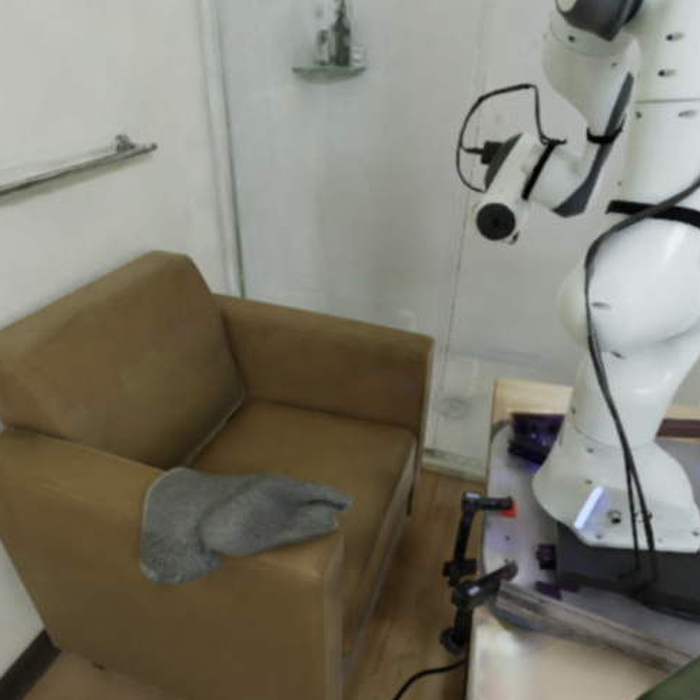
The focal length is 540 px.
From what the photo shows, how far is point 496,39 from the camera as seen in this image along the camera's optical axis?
198.0cm

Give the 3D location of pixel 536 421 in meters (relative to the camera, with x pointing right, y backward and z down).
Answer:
(0.330, -0.955, 0.130)

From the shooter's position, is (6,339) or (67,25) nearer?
(6,339)

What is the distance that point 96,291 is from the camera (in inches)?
46.48

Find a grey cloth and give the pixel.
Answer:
[271, 507]

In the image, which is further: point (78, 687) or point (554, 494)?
point (78, 687)

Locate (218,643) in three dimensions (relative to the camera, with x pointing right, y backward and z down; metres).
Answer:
(-0.239, -0.953, 0.533)

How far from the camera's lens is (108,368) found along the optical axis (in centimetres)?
110.0

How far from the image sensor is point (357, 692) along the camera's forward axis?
1.289 m

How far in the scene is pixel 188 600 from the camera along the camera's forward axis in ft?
3.000

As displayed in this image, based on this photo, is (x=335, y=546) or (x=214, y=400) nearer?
(x=335, y=546)

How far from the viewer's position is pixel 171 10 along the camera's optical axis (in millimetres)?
1360

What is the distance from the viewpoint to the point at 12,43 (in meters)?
0.976

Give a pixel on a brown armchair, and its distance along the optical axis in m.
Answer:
(234, 387), 1.500 m

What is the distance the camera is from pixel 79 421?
1.031 meters

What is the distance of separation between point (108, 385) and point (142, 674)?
63.6 centimetres

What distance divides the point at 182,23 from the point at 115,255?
0.635 meters

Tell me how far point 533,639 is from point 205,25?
63.47 inches

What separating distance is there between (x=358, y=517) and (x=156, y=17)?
127.0 centimetres
